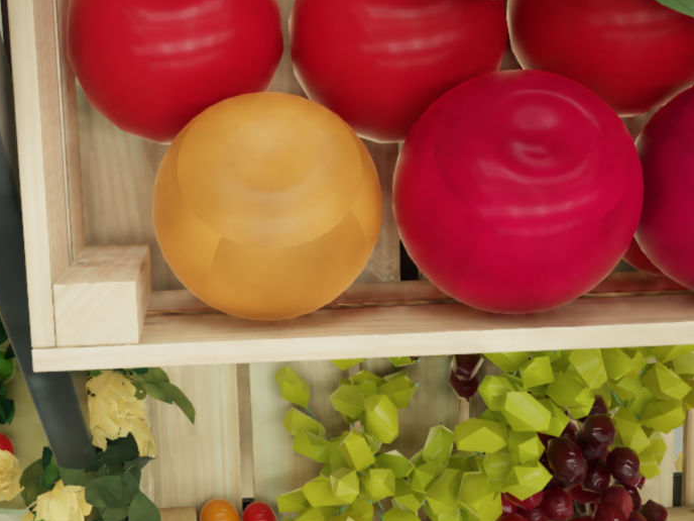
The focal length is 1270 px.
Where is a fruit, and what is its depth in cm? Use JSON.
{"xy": [275, 183], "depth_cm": 40.6}
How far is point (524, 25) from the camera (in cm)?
47.1
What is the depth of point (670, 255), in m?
0.44
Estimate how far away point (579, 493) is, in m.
0.75
